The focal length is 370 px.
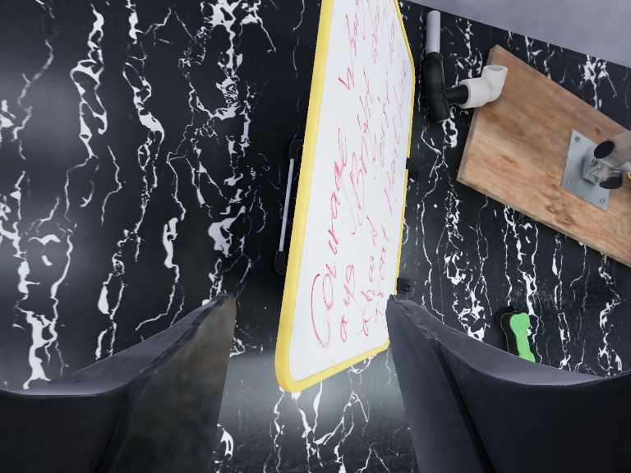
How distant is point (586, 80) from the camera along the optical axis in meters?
0.622

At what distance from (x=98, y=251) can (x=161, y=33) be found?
244mm

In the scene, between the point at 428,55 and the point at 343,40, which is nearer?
the point at 343,40

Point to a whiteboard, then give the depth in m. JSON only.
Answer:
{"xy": [363, 78], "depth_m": 0.285}

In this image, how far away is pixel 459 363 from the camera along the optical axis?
81mm

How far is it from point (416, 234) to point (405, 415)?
227 mm

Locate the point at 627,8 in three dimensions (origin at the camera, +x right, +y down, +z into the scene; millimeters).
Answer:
(448, -327, 531)

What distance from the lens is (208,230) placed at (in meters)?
0.400

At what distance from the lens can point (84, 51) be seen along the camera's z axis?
376 mm

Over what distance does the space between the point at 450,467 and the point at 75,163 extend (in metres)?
0.406

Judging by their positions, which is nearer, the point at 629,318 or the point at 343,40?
the point at 343,40

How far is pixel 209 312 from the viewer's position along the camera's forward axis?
0.365 feet

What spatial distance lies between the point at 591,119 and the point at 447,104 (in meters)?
0.291

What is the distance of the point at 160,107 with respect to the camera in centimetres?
39.5

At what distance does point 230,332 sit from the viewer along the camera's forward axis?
0.449ft

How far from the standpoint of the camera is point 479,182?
51.0 cm

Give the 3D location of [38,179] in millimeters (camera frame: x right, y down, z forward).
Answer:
(-265, -54, 353)

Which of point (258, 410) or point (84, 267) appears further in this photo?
point (258, 410)
